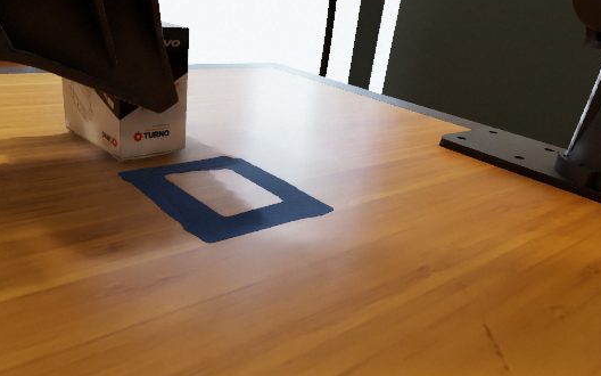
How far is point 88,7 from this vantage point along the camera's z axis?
179mm

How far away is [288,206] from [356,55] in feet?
4.36

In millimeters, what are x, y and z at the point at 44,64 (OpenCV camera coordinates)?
(-87, -41, 167)

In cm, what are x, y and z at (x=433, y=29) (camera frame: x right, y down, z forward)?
(32.7, -38.9, 130.2)

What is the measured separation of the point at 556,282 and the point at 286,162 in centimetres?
13.9

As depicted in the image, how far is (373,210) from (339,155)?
0.07m

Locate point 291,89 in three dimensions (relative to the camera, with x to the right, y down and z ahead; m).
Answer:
(-0.009, -0.086, 0.449)

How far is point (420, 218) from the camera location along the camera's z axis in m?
0.22

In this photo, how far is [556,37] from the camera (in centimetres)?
112.3

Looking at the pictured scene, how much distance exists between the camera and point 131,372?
0.11 m

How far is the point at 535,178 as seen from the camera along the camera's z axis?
29.1 cm

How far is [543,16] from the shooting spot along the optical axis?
44.49 inches

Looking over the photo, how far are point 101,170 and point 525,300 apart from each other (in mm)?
181

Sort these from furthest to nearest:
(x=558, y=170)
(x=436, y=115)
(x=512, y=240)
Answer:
(x=436, y=115) > (x=558, y=170) > (x=512, y=240)

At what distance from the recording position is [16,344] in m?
0.11

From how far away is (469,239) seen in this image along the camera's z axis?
8.07 inches

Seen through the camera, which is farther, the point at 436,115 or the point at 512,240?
the point at 436,115

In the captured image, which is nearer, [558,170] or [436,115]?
[558,170]

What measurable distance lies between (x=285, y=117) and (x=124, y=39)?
0.17 meters

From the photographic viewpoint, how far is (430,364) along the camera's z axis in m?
0.13

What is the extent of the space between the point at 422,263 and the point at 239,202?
0.261ft

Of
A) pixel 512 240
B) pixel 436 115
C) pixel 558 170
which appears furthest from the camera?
pixel 436 115
